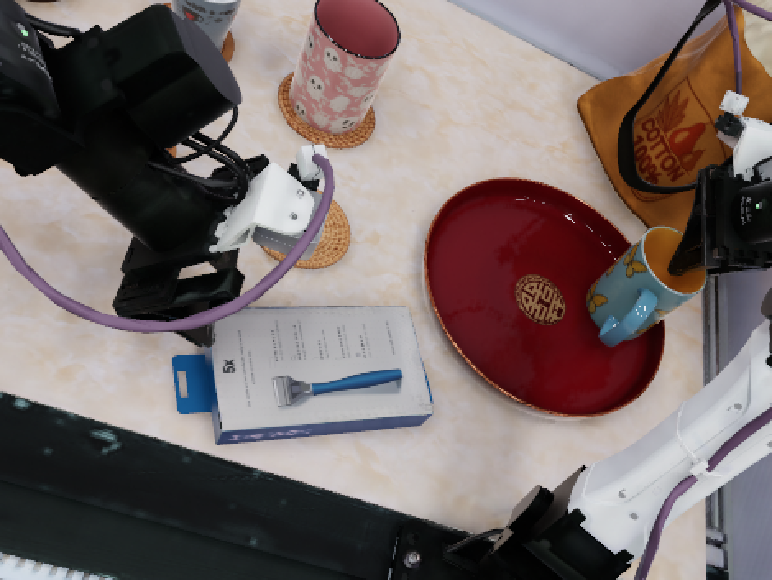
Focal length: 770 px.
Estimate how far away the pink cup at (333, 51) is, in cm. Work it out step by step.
Real size ~ 8.5 cm
Edges: (304, 37), (384, 75)
Apparent size = sqrt((384 - 304)**2 + (75 - 37)**2) = 89 px
Depth = focal length * real size / apparent size = 770 * 8.5 / 89 = 73.5 cm
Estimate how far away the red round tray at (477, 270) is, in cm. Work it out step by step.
Real size ~ 29.6 cm
Edges: (486, 181), (591, 417)
Apparent size = sqrt((591 - 486)**2 + (417 - 181)**2) = 258 px
Depth = focal length * real size / apparent size = 770 * 29.6 / 258 = 88.3 cm
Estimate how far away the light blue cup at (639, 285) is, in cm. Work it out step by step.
Real size ~ 8.2 cm
Edges: (619, 258), (665, 318)
Apparent size = sqrt((665 - 619)**2 + (318 - 258)**2) = 76 px
Depth = focal length * real size / apparent size = 770 * 8.2 / 76 = 83.1 cm
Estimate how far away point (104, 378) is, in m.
0.630
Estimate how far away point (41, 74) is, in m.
0.407
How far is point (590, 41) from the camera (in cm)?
110.3
